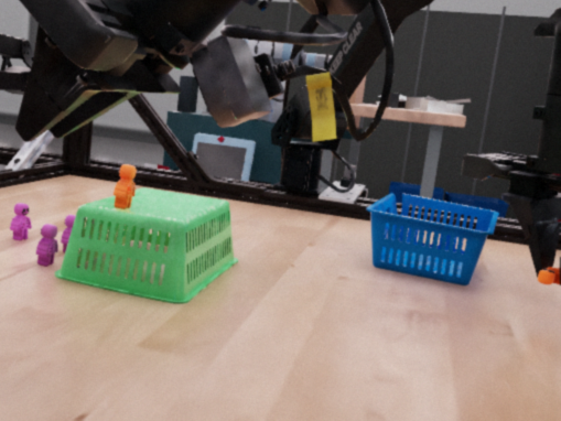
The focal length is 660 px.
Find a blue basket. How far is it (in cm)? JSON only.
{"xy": [460, 265], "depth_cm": 69.4}
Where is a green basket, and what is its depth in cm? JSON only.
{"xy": [202, 250], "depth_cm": 53.8}
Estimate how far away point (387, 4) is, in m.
0.75
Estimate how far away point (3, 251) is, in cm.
58.4
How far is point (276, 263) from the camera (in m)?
0.63
